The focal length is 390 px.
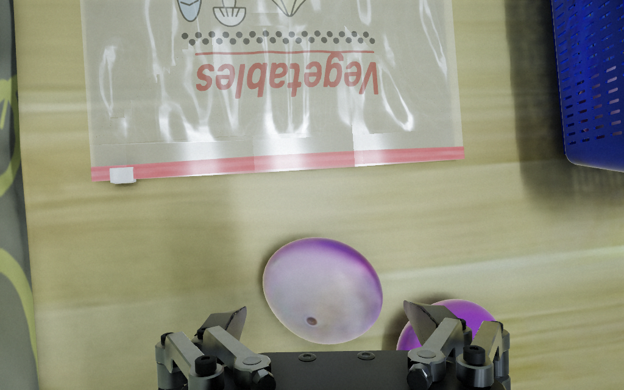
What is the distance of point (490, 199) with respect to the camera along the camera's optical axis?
0.327 metres

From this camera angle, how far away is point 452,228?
1.051 feet

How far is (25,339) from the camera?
0.260 metres

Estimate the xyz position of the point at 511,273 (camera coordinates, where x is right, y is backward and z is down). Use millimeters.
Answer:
(168, -328, 66)

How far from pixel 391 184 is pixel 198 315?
0.583ft

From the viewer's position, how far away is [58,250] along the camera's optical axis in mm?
273

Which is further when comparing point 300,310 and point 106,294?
point 106,294

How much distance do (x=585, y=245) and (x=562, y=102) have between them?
0.126 meters

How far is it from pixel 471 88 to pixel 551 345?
0.228 m

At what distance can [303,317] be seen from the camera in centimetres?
24.6

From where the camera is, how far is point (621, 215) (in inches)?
13.64

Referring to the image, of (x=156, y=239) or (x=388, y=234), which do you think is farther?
(x=388, y=234)

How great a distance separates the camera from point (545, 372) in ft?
1.086

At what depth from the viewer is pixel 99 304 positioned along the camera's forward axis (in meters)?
0.276

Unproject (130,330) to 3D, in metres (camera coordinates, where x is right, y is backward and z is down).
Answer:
(-0.130, -0.279, 0.097)

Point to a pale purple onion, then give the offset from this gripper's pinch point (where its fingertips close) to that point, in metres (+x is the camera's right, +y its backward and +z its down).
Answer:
(295, 285), offset (-0.018, -0.016, -0.008)

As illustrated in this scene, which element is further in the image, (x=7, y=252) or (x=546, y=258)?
(x=546, y=258)

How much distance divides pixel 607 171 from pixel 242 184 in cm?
31.7
